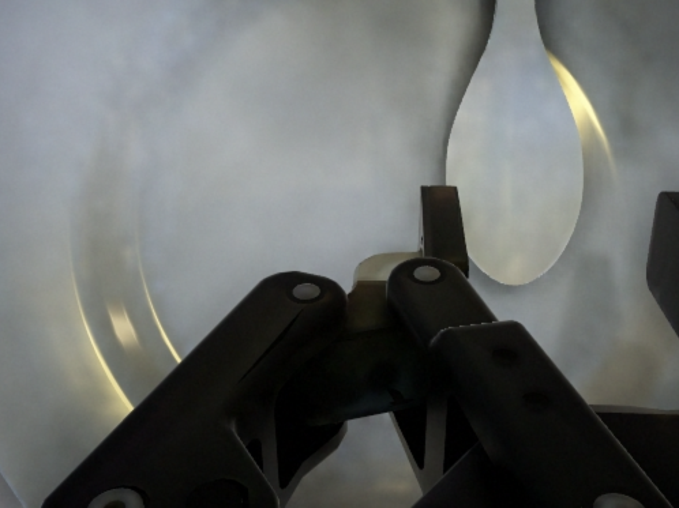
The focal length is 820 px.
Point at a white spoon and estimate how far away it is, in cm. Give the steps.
Pixel: (528, 210)
Edges: (453, 123), (576, 123)
Size in the image = 576 - 453 = 123 px
Physical size ~ 2.9 cm
Distance = focal length * physical size / size in the image = 820 * 2.9 / 123 = 19.3 cm
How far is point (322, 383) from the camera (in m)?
0.122
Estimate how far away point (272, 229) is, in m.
0.202
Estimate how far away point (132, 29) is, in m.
0.198
